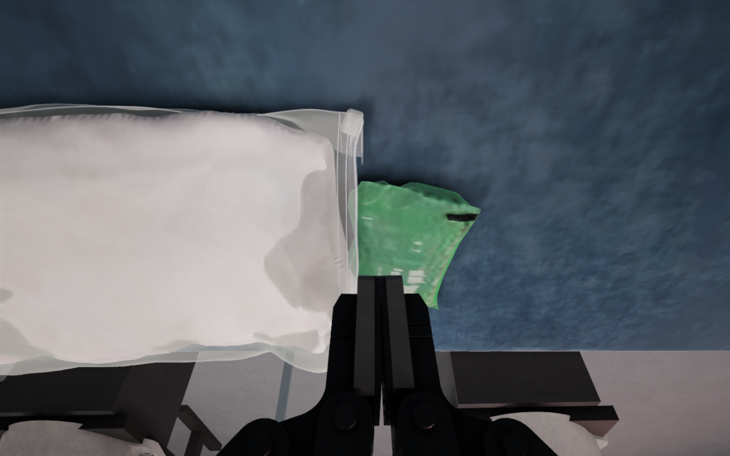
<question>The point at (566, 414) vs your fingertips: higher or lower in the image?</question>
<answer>lower</answer>
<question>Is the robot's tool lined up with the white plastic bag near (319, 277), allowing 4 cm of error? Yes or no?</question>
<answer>no</answer>
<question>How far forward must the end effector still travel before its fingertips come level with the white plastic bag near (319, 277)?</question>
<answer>5.7 cm</answer>
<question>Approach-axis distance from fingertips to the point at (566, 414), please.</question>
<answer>9.3 cm</answer>
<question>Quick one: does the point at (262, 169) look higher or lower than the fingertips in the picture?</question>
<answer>higher</answer>
